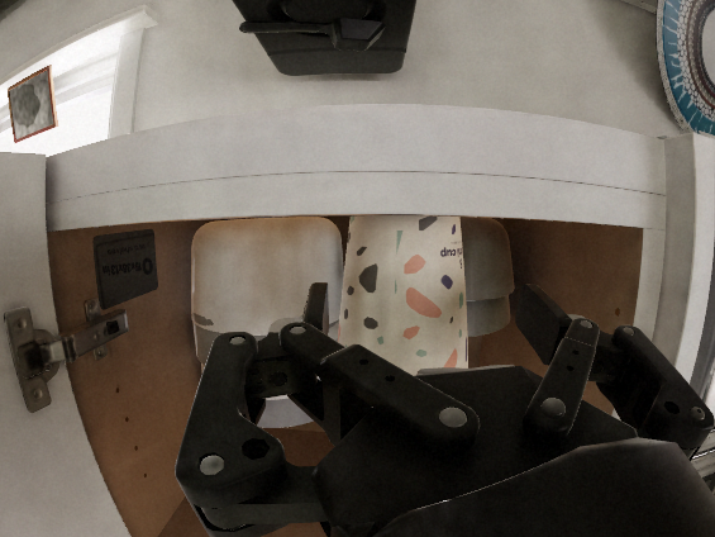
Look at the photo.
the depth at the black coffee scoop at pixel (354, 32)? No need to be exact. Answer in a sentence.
The distance between the lens and the black coffee scoop at pixel (354, 32) is 30 cm.
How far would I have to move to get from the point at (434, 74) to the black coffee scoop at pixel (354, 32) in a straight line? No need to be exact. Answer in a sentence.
A string stretched from the point at (434, 74) to the black coffee scoop at pixel (354, 32) would measure 21 cm.
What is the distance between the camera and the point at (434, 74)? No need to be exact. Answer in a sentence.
The depth of the point at (434, 74) is 47 cm.
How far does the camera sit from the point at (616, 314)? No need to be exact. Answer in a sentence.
The distance from the camera to the point at (616, 314) is 17 cm.
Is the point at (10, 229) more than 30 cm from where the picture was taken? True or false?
False.
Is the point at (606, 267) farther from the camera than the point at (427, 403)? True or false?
True.
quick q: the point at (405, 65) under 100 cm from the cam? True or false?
True.
